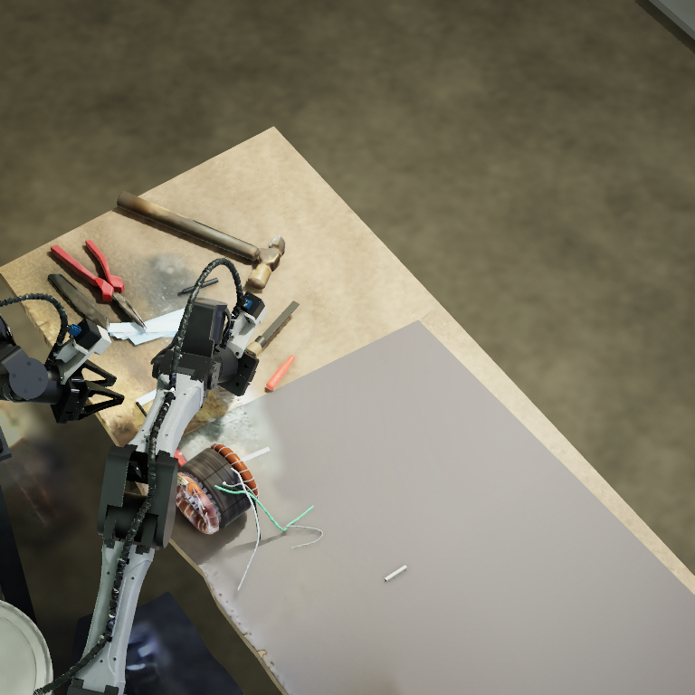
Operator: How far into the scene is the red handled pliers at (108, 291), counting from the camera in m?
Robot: 2.78m.
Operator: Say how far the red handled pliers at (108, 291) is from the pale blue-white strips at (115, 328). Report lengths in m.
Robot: 0.07m.
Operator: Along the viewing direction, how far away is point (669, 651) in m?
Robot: 2.46m.
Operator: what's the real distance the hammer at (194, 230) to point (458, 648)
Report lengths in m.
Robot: 0.84m.
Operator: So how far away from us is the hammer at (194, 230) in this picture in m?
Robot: 2.85m.
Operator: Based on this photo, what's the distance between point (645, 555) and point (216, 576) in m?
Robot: 0.63m.
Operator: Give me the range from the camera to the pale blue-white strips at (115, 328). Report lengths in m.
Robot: 2.75m.
